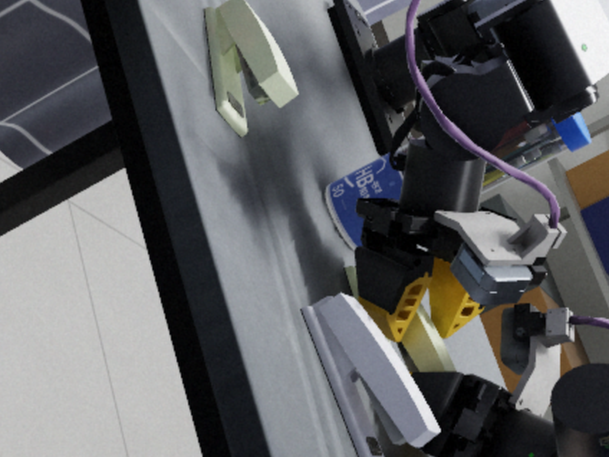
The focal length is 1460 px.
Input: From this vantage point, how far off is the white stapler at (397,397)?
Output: Estimated at 0.94m.
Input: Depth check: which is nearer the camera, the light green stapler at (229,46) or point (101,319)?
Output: The closer one is the light green stapler at (229,46).
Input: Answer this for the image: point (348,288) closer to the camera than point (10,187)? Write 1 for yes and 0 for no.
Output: 1
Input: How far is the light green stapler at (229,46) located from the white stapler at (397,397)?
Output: They're about 0.29m apart.
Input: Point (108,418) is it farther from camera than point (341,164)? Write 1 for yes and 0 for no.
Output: 1
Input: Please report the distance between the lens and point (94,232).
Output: The depth is 2.57m.
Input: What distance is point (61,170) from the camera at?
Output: Estimated at 1.68m.
